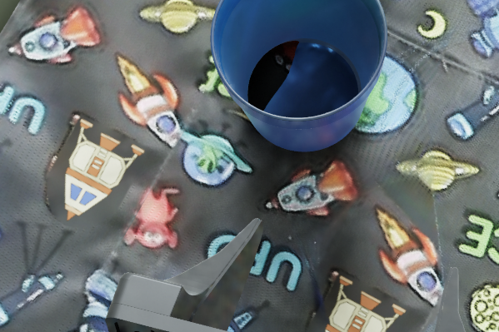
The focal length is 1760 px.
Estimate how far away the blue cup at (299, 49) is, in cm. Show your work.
Physical size ≈ 7.6 cm
Edge pixels: (215, 8), (374, 86)
Apparent size = sqrt((374 - 215)^2 + (86 - 8)^2) = 177 px
Distance = focal length * physical size / apparent size = 1760 * 7.6 / 177 = 75.6 cm
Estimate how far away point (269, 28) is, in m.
0.803
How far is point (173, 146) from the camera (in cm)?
81.7
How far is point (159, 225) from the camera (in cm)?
80.8
